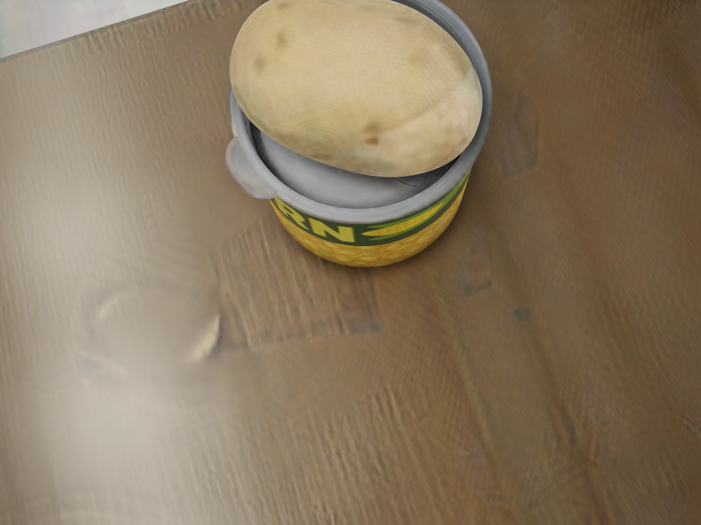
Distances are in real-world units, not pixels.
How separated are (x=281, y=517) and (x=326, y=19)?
0.142 m

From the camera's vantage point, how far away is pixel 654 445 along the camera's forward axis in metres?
0.230

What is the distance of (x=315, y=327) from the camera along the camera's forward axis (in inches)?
9.52

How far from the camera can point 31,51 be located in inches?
10.49

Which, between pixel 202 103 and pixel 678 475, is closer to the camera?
pixel 678 475

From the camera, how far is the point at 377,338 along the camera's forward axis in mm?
240

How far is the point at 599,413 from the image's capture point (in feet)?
0.762

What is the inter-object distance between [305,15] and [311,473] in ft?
0.430

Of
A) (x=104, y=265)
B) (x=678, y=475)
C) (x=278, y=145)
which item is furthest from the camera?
(x=104, y=265)

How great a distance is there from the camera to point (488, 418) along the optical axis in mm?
233

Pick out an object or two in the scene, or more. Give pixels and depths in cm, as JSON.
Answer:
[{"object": "light brown potato", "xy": [320, 58], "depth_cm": 17.3}]

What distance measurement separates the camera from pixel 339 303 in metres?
0.243

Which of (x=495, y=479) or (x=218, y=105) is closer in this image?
(x=495, y=479)

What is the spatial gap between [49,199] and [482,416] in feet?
0.506

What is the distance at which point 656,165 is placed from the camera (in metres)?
0.248

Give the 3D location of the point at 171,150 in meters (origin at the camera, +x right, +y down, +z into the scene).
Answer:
(-0.059, -0.037, 0.256)

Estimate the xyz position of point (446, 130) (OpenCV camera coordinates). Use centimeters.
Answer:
(2.1, -2.9, 17.4)

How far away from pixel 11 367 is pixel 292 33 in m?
0.142
